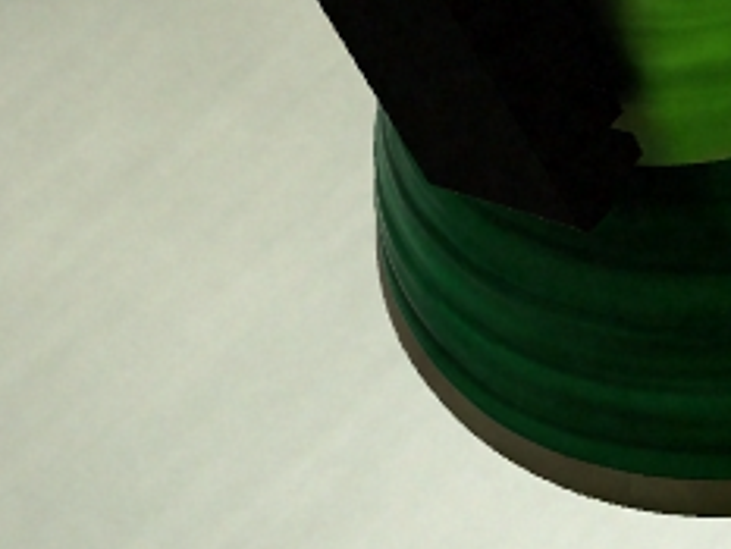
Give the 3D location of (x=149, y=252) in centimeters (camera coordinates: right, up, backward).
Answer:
(-2.9, 0.3, -107.9)

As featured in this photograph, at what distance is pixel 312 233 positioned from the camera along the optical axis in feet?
3.541

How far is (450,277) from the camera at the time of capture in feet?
1.974

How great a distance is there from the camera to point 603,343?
0.594 m

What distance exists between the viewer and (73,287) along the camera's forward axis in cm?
107.7

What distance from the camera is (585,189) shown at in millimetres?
574

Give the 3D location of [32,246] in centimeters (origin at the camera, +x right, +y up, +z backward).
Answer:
(-4.4, 0.4, -108.1)

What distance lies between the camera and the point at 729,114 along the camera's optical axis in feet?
1.895

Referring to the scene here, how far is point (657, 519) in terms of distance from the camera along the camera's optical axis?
1.051m

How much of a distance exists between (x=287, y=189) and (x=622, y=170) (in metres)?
0.509

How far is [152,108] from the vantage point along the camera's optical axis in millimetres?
1092

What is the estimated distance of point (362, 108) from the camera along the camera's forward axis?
1.090 metres

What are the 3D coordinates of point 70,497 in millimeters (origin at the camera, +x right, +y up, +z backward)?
(-38, -29, -1058)
